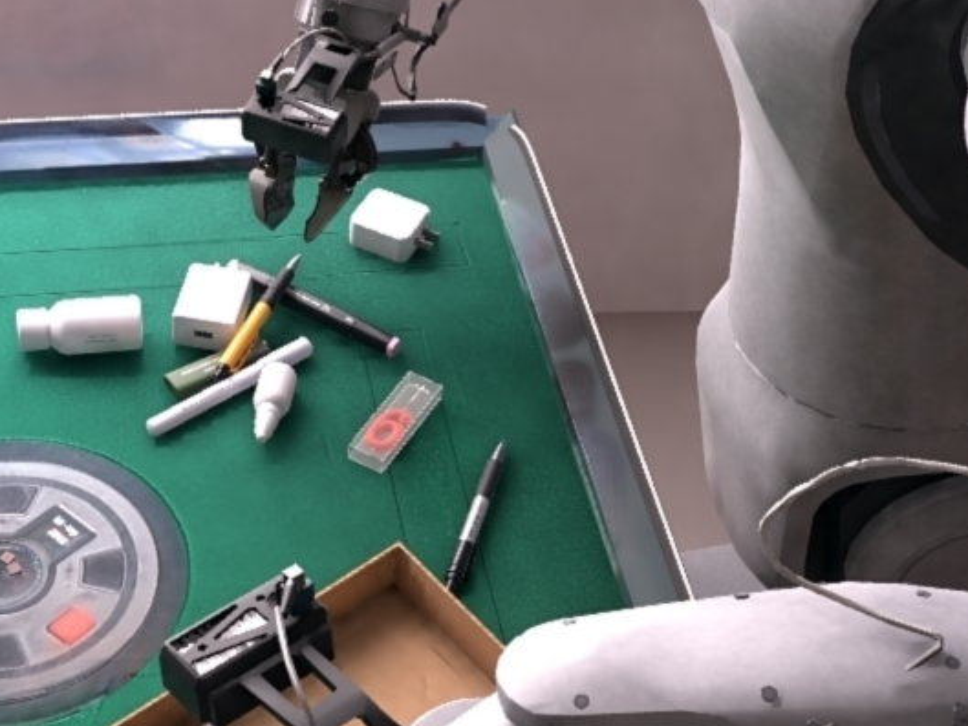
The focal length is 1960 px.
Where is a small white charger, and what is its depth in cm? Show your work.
Pixel: (383, 218)
Opposite edges: (355, 212), (422, 237)
Span in pixels = sqrt((422 - 355)**2 + (237 - 212)**2) = 72 px
Physical span ~ 5.8 cm
Distance = focal length * physical span / span in pixels = 1960 * 5.8 / 72 = 157.9 cm
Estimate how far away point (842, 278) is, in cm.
115.4
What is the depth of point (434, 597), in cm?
127.2
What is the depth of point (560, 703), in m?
0.646
